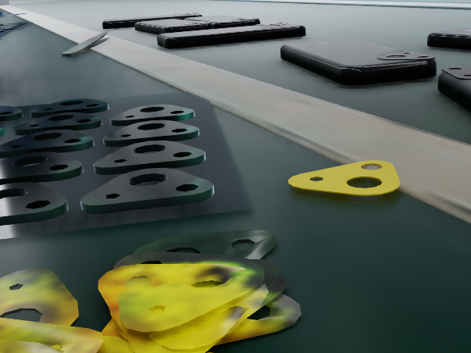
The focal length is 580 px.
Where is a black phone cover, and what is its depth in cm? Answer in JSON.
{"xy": [177, 38], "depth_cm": 42.9}
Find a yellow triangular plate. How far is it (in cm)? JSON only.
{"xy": [389, 180], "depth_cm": 13.3}
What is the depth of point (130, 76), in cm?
31.0
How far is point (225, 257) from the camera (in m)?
0.102
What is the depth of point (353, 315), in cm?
8.5
